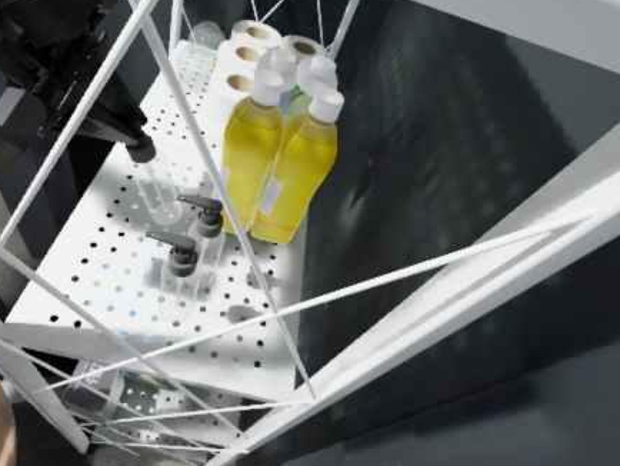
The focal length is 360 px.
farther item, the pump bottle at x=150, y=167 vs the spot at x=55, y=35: The pump bottle at x=150, y=167
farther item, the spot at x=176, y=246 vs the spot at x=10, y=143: The spot at x=176, y=246
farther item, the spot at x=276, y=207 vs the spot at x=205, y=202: The spot at x=276, y=207
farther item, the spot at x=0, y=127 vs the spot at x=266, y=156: The spot at x=266, y=156
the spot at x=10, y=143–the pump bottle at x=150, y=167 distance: 139 mm
